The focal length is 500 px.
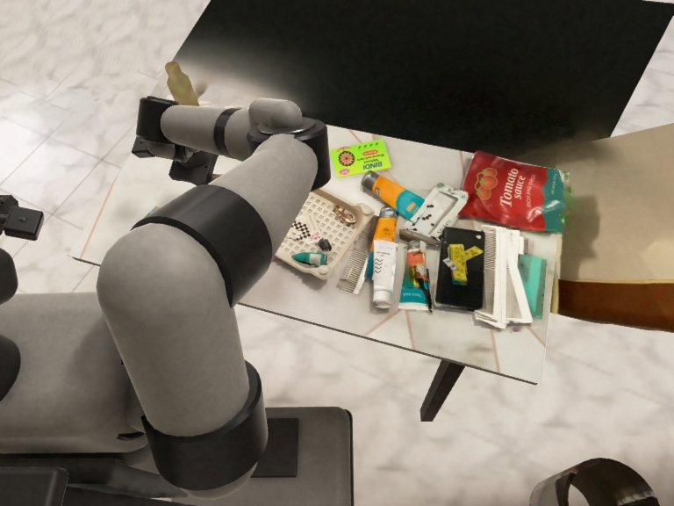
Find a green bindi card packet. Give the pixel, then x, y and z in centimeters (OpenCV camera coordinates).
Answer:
(369, 151), at (7.0, -22.1, 109.2)

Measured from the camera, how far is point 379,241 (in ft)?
3.13

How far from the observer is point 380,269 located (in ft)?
3.01

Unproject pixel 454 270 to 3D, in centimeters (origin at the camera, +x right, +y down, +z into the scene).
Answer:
(21.4, 3.1, 91.5)

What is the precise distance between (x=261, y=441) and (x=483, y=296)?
1.961 feet

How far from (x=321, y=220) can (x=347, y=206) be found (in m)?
0.06

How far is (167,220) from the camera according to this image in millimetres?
325

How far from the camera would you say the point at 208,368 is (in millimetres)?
338

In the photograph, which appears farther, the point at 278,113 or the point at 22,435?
the point at 278,113

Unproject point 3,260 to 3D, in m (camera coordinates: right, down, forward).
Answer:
(-0.182, 0.004, 0.274)

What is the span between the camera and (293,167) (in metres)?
0.46

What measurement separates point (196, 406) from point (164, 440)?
0.04 metres

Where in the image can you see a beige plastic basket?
[366, 214]

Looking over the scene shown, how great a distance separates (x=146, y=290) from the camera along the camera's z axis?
296mm

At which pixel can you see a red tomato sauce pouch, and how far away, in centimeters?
[510,191], 100.2 centimeters

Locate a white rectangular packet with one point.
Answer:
[449,202]

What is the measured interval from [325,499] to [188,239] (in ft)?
3.80

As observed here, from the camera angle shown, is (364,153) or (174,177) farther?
(364,153)

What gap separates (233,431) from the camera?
37.4 cm

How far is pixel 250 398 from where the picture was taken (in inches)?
15.53

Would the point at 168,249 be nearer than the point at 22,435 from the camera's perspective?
Yes
